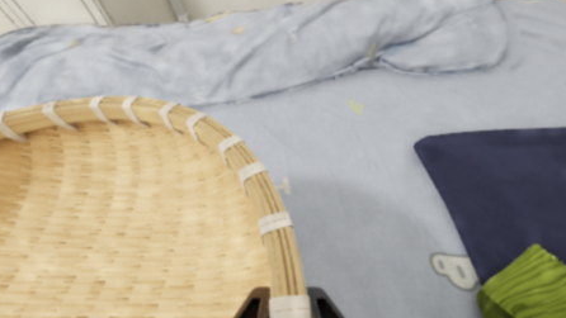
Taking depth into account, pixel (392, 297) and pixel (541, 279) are 0.111 m apart.
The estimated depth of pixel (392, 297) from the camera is 0.229 m.
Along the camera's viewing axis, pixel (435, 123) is 0.374 m out.
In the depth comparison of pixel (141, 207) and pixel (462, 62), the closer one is pixel (141, 207).
